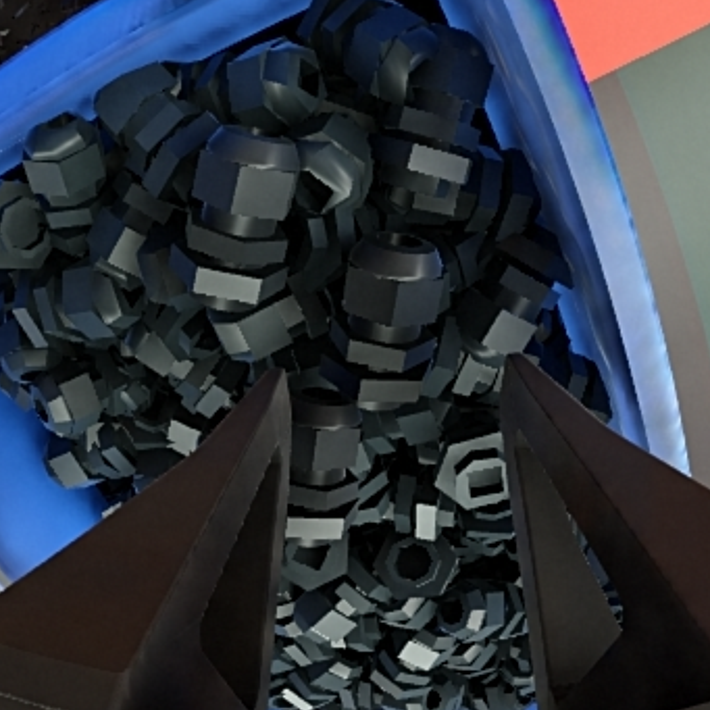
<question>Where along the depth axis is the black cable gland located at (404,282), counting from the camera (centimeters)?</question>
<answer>10.7</answer>
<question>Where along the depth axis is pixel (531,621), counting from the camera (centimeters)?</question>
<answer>9.5</answer>
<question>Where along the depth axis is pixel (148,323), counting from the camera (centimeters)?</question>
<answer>14.0</answer>
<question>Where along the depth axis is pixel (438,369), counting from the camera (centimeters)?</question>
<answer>13.5</answer>
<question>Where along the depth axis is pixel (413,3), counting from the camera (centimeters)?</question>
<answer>12.0</answer>
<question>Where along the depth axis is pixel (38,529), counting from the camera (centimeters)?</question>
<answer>15.8</answer>
